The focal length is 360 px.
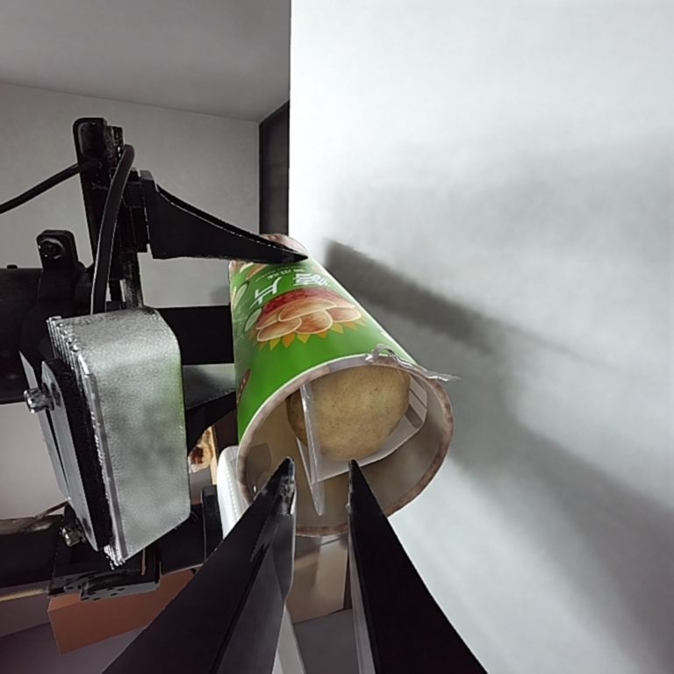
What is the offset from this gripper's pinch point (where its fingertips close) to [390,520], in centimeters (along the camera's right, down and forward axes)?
(3.7, 7.2, 11.6)

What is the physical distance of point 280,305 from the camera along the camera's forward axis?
5.54 inches

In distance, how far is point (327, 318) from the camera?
0.12m

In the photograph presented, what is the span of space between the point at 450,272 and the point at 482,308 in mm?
24

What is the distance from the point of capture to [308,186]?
1.025 ft

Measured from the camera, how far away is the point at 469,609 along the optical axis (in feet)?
0.53

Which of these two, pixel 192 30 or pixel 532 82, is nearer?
pixel 532 82

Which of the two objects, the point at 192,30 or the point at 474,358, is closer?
the point at 474,358

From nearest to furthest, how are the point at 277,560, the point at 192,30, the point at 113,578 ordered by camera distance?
1. the point at 277,560
2. the point at 113,578
3. the point at 192,30

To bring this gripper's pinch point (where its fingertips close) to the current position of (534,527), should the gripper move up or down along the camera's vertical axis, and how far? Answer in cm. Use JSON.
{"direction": "down", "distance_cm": 2.6}

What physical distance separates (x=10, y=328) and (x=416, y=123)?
0.19m

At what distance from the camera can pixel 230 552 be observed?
0.07 meters

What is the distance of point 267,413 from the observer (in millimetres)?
95

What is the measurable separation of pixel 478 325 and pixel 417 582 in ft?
0.33

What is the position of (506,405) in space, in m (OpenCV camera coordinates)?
(0.063, 0.026, 0.134)

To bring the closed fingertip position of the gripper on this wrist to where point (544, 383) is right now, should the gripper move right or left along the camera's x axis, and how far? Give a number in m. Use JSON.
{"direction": "right", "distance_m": 0.073}

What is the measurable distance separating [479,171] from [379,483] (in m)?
0.12

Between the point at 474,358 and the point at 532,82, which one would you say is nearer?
the point at 532,82

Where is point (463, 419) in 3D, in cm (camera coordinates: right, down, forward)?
(5.5, 3.6, 15.6)

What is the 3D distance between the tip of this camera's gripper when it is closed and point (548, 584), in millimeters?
90

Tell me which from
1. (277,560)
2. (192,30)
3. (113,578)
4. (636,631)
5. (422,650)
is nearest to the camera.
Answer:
(422,650)

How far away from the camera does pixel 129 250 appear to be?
15.1 centimetres

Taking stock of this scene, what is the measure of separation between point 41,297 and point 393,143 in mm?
173

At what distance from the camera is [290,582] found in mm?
86

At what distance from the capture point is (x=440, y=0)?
0.492 feet

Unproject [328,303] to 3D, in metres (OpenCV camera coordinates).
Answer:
(-0.003, -0.013, 0.137)

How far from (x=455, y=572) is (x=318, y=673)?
24.2 centimetres
